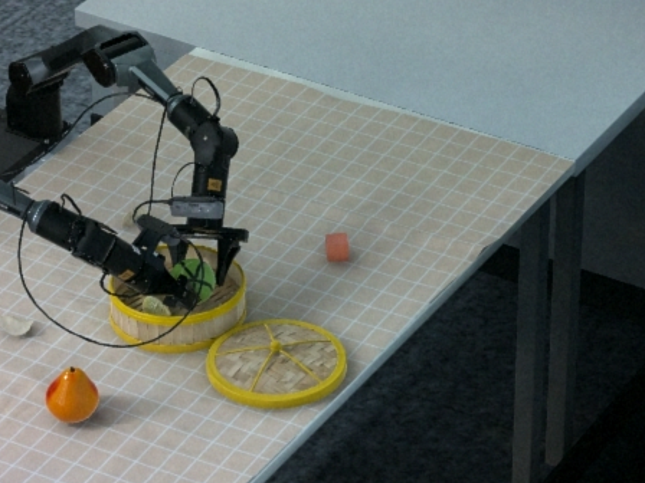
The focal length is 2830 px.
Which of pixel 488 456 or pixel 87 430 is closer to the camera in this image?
pixel 87 430

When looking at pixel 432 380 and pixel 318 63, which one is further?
pixel 432 380

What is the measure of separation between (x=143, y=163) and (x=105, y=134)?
0.398 ft

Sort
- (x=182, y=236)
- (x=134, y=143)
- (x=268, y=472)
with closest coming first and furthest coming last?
(x=268, y=472)
(x=182, y=236)
(x=134, y=143)

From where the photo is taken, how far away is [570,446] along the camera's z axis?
5428 millimetres

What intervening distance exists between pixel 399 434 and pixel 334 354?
111.3 cm

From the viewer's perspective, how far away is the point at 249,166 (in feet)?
16.208

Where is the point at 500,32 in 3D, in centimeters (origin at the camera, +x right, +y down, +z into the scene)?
(33.6, -39.6, 533.7)

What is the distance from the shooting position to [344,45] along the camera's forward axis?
5.301 meters

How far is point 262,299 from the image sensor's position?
4598 mm

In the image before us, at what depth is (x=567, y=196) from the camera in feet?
16.704

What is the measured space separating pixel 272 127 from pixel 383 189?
0.286 meters

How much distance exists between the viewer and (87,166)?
4946 millimetres

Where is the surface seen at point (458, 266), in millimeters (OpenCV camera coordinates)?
(225, 42, 4671)

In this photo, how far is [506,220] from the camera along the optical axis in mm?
4788

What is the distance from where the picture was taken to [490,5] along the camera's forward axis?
5.427m

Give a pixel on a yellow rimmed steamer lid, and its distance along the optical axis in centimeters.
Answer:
(258, 380), 437.5 centimeters

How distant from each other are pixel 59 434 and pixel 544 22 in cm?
152.0
